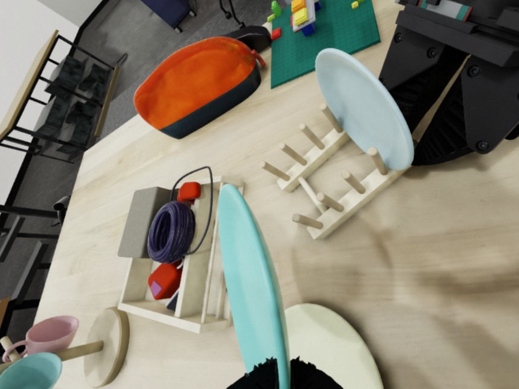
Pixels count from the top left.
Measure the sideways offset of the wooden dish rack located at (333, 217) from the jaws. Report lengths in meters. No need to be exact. right 0.05 m
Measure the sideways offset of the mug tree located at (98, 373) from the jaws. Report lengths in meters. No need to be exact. left 0.27 m
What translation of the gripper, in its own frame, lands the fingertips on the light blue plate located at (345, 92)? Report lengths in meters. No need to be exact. right 0.05 m, up 0.11 m, forward 0.14 m
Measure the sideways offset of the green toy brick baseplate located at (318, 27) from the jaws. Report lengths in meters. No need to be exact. right 0.05 m
